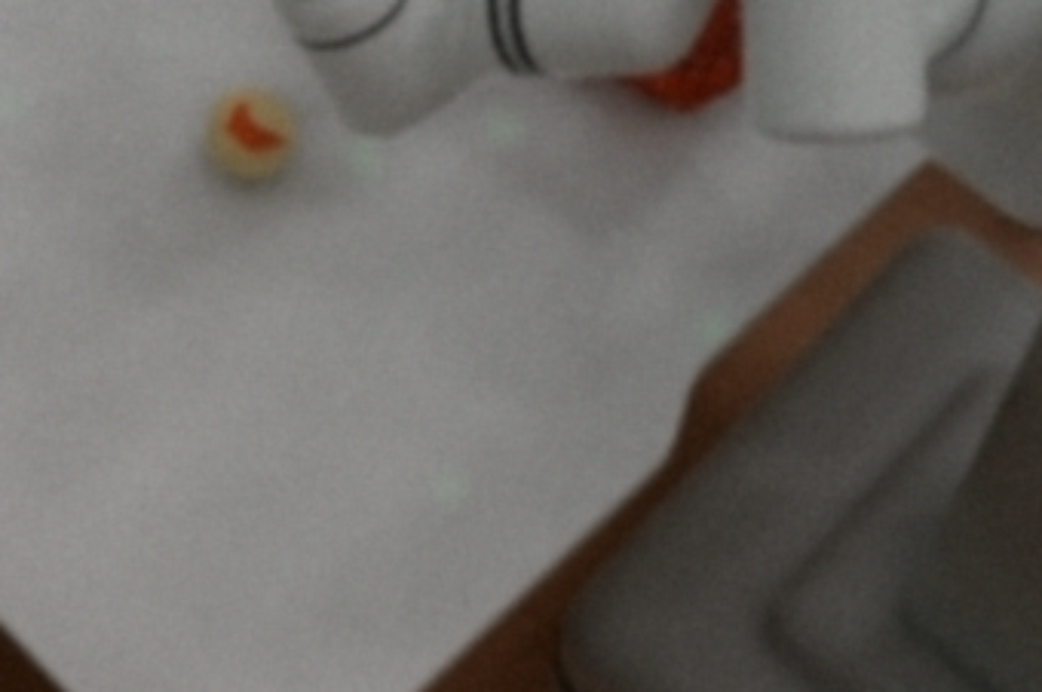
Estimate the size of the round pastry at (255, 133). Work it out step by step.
Actual span: about 5.9 cm
Opposite edges: (205, 133), (296, 133)
Apparent span = 296 - 205 = 91 px
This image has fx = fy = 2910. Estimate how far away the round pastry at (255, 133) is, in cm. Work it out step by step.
Depth = focal length * actual span / apparent span = 2910 * 5.9 / 91 = 188.7 cm
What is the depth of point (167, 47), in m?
1.967
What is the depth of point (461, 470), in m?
1.843
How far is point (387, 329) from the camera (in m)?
1.882
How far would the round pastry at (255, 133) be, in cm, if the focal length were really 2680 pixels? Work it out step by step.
Depth = focal length * actual span / apparent span = 2680 * 5.9 / 91 = 173.8 cm
